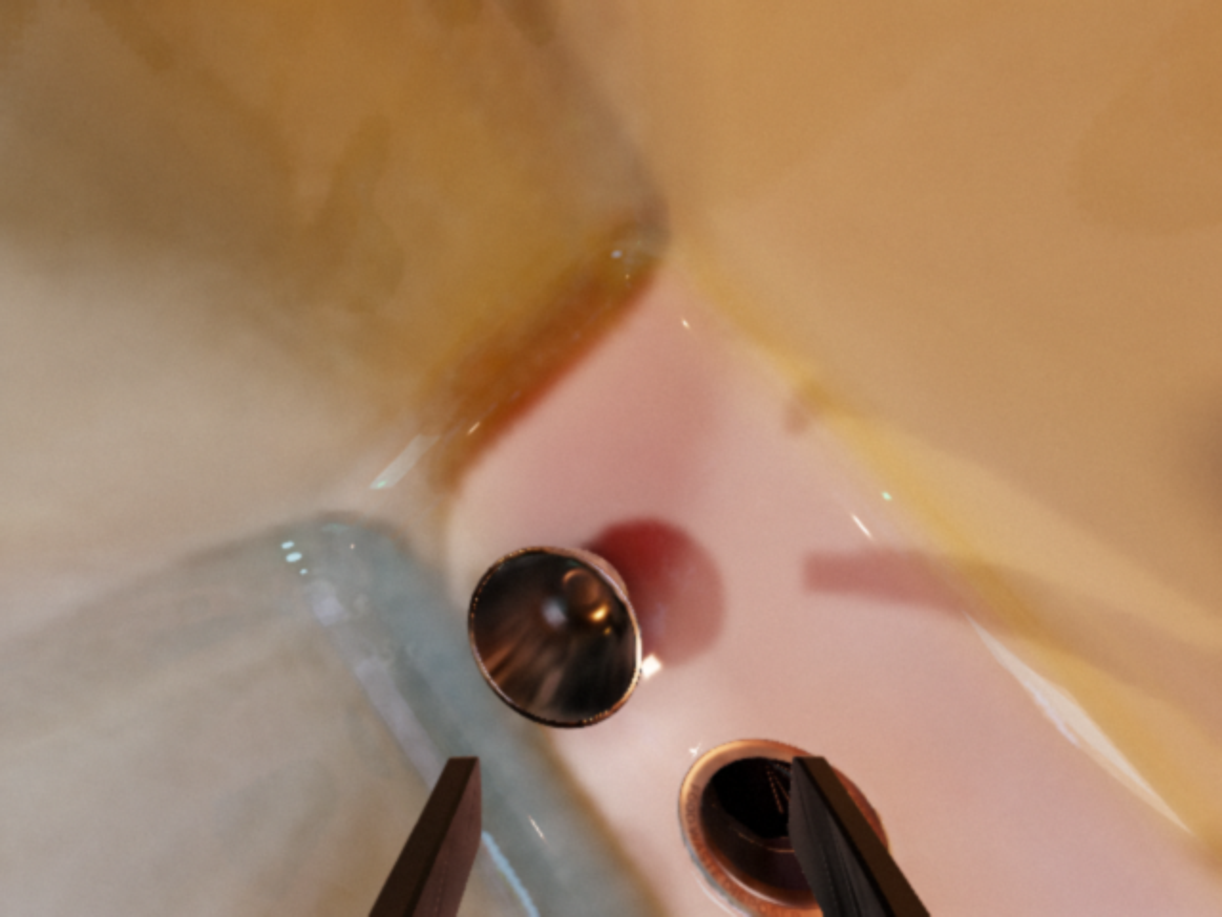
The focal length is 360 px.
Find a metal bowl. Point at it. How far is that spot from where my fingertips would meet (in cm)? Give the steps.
Where the fingertips would meet: pixel (634, 757), depth ≈ 9.3 cm
Metal bowl: pixel (579, 640), depth ≈ 22.4 cm
Forward = object depth - fingertip depth = 22.4 - 9.3 = 13.1 cm
Right of the fingertips ≈ -2.6 cm
Down from the fingertips ≈ 3.6 cm
Distance = √(forward² + right² + down²) = √(13.1² + (-2.6)² + 3.6²) = 13.8 cm
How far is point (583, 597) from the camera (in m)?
0.230
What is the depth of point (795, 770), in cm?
8.2
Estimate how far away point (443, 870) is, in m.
0.065
